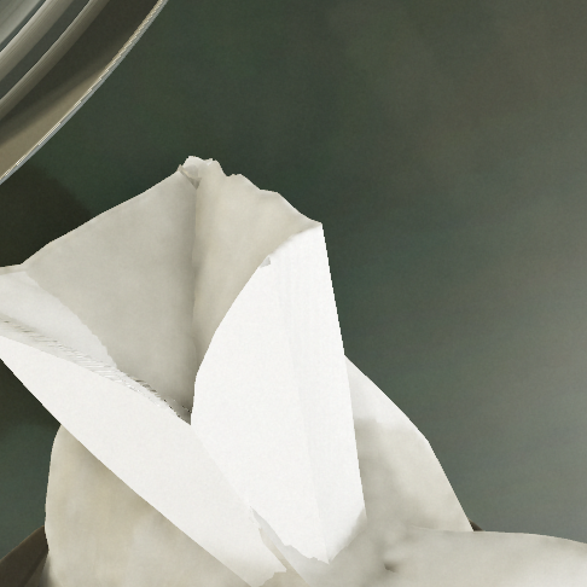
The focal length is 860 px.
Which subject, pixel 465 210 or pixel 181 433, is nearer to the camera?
pixel 181 433

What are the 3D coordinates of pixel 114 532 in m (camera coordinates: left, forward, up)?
(0.014, 0.066, -0.018)

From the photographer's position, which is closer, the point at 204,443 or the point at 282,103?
the point at 204,443

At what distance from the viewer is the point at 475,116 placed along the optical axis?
15.3 centimetres

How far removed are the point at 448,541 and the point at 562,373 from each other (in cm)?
10.9

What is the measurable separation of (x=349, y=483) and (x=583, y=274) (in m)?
0.111

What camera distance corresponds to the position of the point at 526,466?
16.4cm

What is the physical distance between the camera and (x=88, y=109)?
0.151m

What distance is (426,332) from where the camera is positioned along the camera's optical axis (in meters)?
0.160

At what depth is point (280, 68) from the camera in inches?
5.94

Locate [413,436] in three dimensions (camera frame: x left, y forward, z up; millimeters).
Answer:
(-10, 73, -12)

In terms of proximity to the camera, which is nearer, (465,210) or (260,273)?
(260,273)

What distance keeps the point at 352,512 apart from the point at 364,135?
0.103 m

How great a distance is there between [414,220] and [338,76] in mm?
29

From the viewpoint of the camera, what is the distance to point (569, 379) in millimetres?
162

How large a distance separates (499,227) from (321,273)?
10.8 cm

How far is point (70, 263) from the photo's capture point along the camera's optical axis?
2.65 inches

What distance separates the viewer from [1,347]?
5.4 cm

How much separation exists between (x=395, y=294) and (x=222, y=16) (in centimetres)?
5.9

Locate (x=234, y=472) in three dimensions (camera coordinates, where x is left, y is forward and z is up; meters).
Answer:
(0.004, 0.055, -0.011)

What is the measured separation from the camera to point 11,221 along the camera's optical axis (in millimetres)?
154
